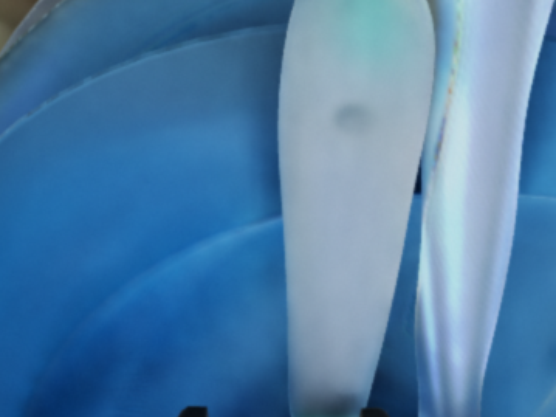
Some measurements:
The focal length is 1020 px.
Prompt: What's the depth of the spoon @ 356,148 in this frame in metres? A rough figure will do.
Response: roughly 0.10 m

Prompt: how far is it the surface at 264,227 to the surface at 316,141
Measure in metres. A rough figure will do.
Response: roughly 0.04 m

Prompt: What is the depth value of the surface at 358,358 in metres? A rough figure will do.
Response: roughly 0.13 m

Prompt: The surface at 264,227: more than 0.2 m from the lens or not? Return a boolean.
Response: false

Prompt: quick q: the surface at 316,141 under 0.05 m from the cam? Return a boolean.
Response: false

